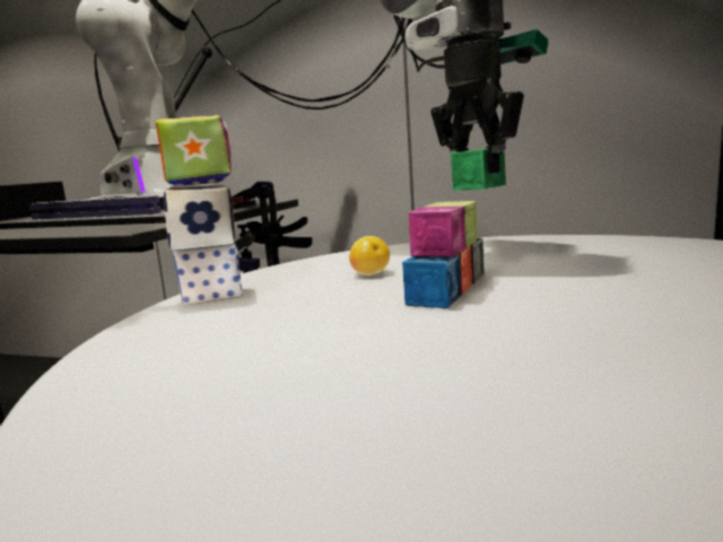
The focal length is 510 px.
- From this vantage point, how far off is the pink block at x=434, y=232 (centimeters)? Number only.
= 60.2
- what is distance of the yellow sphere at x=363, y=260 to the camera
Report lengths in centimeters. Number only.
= 74.8
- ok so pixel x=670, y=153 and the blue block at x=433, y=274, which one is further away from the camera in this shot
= pixel x=670, y=153
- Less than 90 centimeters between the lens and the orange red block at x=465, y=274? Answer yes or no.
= yes
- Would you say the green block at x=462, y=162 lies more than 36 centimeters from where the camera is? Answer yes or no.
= yes
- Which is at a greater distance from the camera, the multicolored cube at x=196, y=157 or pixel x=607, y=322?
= multicolored cube at x=196, y=157
